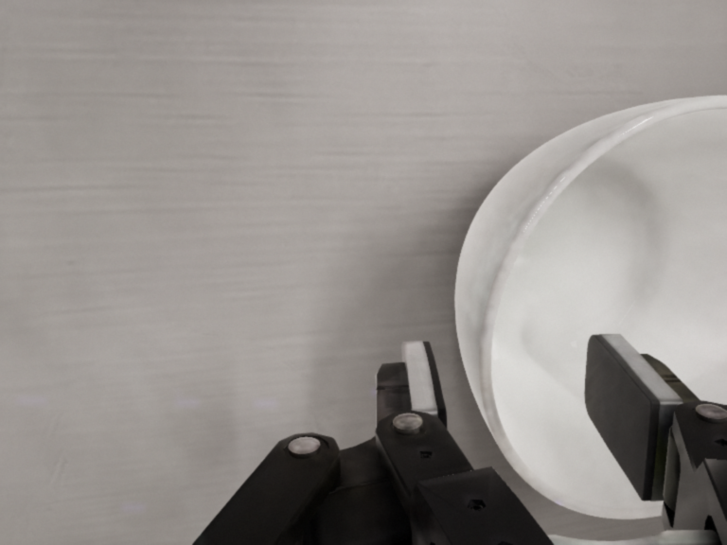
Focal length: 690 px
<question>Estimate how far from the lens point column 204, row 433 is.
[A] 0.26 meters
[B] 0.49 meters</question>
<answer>A</answer>
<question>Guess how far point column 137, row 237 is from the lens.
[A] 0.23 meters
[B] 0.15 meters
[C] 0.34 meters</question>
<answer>A</answer>
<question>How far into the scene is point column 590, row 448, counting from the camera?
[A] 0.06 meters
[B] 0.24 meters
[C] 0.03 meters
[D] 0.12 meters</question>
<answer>B</answer>
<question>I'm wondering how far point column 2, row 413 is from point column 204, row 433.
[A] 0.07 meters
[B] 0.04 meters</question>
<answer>A</answer>
